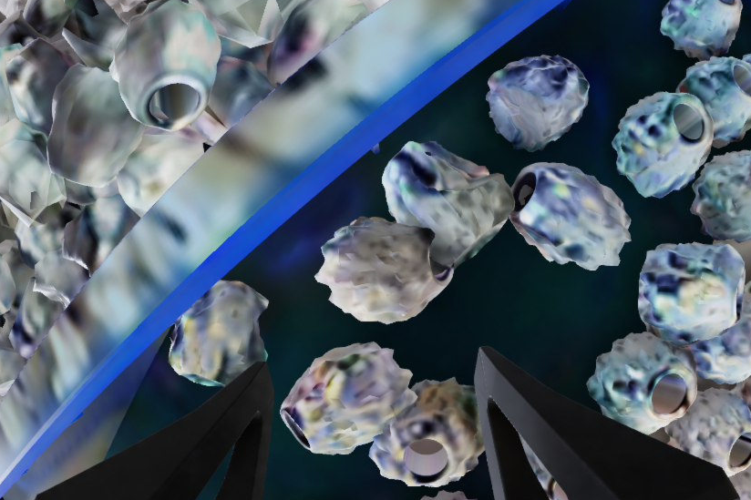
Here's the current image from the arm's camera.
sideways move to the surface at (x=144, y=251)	Left: 2.5 inches.
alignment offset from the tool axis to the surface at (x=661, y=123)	Right: 4.1 inches, up: 2.7 inches.
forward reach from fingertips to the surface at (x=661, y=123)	1.5 inches.
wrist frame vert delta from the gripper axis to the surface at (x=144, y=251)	Up: 1.4 inches.
